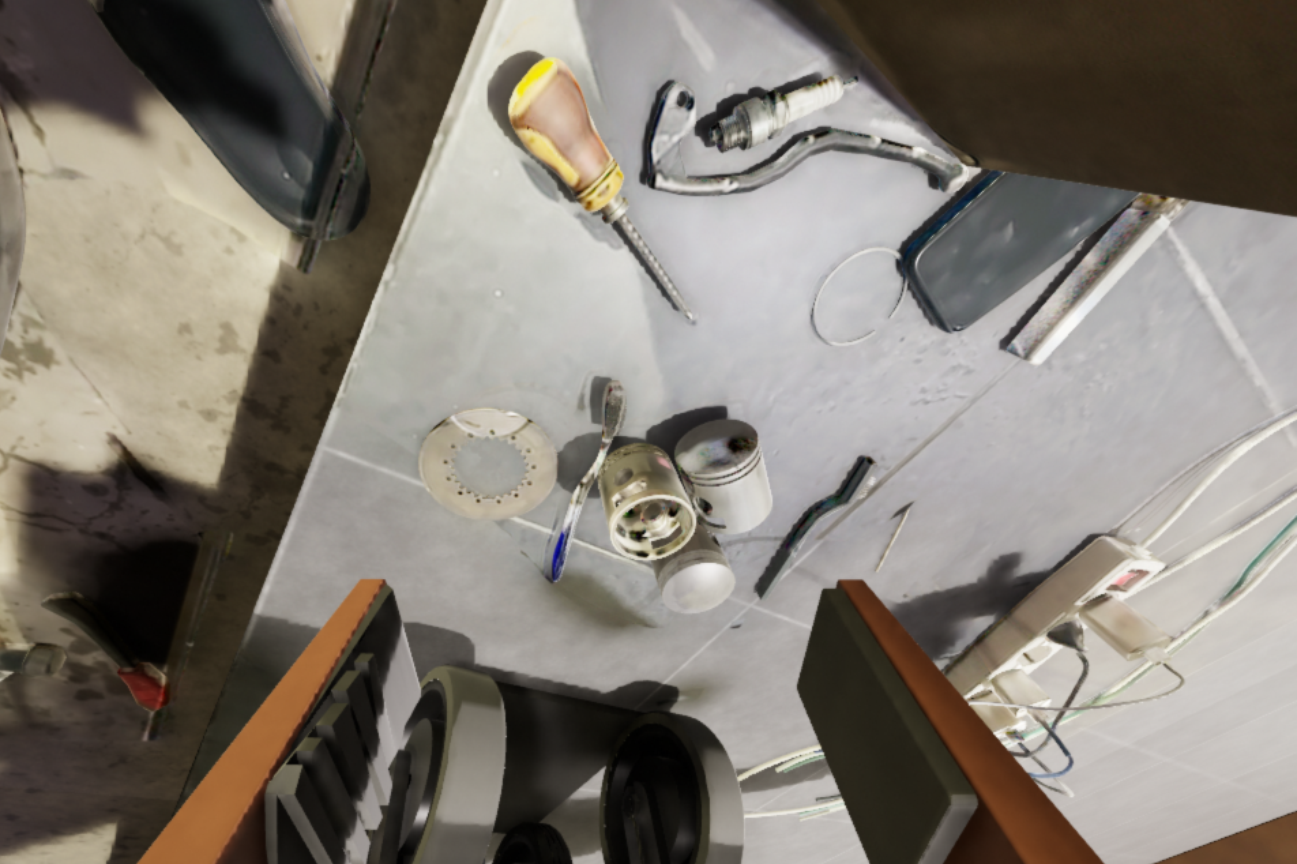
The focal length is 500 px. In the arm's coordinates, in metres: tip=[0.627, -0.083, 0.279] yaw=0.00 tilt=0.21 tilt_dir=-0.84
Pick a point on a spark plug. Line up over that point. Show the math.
Spark plug: at (737, 128)
Going straight down, the gripper lands at: (541, 276)
Error right in the picture ~ 0.098 m
Error up in the picture ~ 0.069 m
Picture right, in the arm's axes = (cos(yaw), sin(yaw)) = (cos(0.00), sin(0.00)) = (1.000, 0.000)
Picture up, in the arm's axes = (-sin(yaw), cos(yaw)) = (0.000, 1.000)
Move = error right * picture right + error up * picture up = 0.098 * (1.000, 0.000) + 0.069 * (0.000, 1.000) = (0.098, 0.069) m
Target = tip + move = (0.627, -0.083) + (0.098, 0.069) = (0.725, -0.014) m
Distance to move = sqrt(0.098**2 + 0.069**2) = 0.120 m
Lined up already (within 0.02 m)? 0.120 >= 0.02, so no
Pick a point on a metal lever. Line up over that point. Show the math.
Metal lever: at (665, 168)
Going straight down, the gripper lands at: (541, 276)
Error right in the picture ~ 0.066 m
Error up in the picture ~ 0.053 m
Picture right, in the arm's axes = (cos(yaw), sin(yaw)) = (cos(0.00), sin(0.00)) = (1.000, 0.000)
Picture up, in the arm's axes = (-sin(yaw), cos(yaw)) = (0.000, 1.000)
Move = error right * picture right + error up * picture up = 0.066 * (1.000, 0.000) + 0.053 * (0.000, 1.000) = (0.066, 0.053) m
Target = tip + move = (0.627, -0.083) + (0.066, 0.053) = (0.693, -0.030) m
Distance to move = sqrt(0.066**2 + 0.053**2) = 0.085 m
Lined up already (within 0.02 m)? 0.085 >= 0.02, so no
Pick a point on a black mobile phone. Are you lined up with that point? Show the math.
Black mobile phone: at (1011, 222)
Going straight down, the gripper lands at: (541, 276)
Error right in the picture ~ 0.276 m
Error up in the picture ~ 0.024 m
Picture right, in the arm's axes = (cos(yaw), sin(yaw)) = (cos(0.00), sin(0.00)) = (1.000, 0.000)
Picture up, in the arm's axes = (-sin(yaw), cos(yaw)) = (0.000, 1.000)
Move = error right * picture right + error up * picture up = 0.276 * (1.000, 0.000) + 0.024 * (0.000, 1.000) = (0.276, 0.024) m
Target = tip + move = (0.627, -0.083) + (0.276, 0.024) = (0.903, -0.059) m
Distance to move = sqrt(0.276**2 + 0.024**2) = 0.277 m
Lined up (within 0.02 m)? 0.277 >= 0.02, so no
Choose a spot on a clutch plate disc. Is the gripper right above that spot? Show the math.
Clutch plate disc: at (482, 423)
Going straight down, the gripper lands at: (541, 276)
Error right in the picture ~ -0.045 m
Error up in the picture ~ -0.092 m
Picture right, in the arm's axes = (cos(yaw), sin(yaw)) = (cos(0.00), sin(0.00)) = (1.000, 0.000)
Picture up, in the arm's axes = (-sin(yaw), cos(yaw)) = (0.000, 1.000)
Move = error right * picture right + error up * picture up = -0.045 * (1.000, 0.000) + (-0.092) * (0.000, 1.000) = (-0.045, -0.092) m
Target = tip + move = (0.627, -0.083) + (-0.045, -0.092) = (0.582, -0.175) m
Distance to move = sqrt((-0.045)**2 + (-0.092)**2) = 0.102 m
Lined up (within 0.02 m)? 0.102 >= 0.02, so no
